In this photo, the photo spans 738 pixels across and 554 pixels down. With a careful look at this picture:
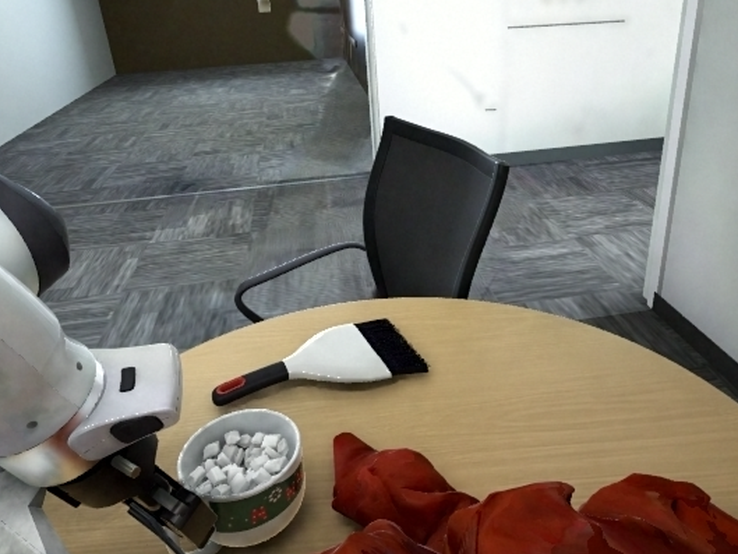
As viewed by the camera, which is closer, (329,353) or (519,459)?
(519,459)

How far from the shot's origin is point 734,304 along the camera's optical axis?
1.749m

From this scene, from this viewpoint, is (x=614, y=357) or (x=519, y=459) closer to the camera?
(x=519, y=459)

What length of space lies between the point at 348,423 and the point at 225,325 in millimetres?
1627

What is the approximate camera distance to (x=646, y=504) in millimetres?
548

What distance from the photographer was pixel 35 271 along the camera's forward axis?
0.463 m

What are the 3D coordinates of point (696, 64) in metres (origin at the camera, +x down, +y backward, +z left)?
(-0.653, -1.749, -1.010)

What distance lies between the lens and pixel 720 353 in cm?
182.0

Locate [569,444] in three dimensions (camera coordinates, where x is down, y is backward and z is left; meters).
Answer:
(0.193, -0.705, -0.238)

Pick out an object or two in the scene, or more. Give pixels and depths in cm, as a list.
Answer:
- chair (438, 244): 118.3 cm

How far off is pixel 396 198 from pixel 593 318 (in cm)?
116.9

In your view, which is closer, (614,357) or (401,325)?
(614,357)

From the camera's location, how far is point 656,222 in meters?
2.099

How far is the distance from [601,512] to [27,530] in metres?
0.444

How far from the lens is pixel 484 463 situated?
691 mm

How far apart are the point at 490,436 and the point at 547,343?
21.3cm

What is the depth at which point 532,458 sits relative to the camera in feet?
2.269

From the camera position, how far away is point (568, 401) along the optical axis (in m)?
0.769
